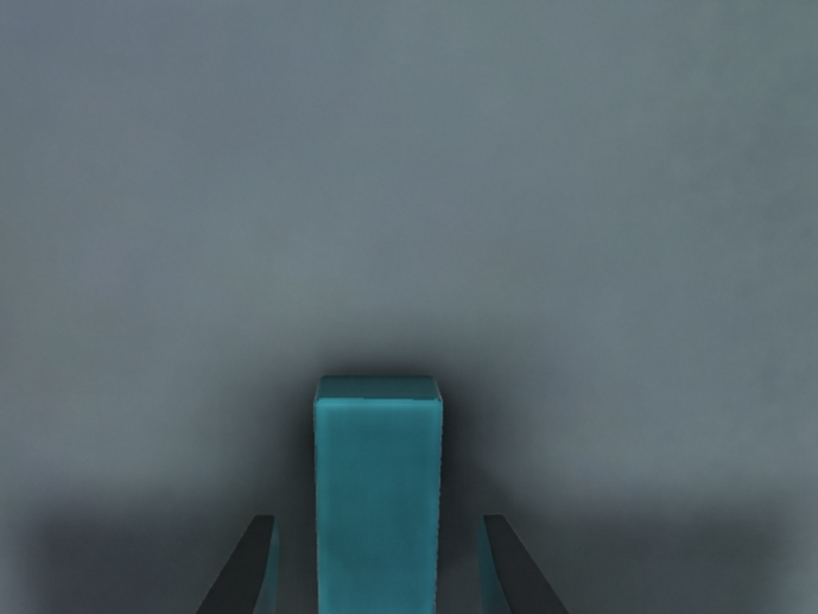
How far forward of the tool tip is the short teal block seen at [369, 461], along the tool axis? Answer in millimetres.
12 millimetres
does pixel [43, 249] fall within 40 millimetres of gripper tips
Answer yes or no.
no
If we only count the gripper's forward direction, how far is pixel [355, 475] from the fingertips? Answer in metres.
0.010 metres
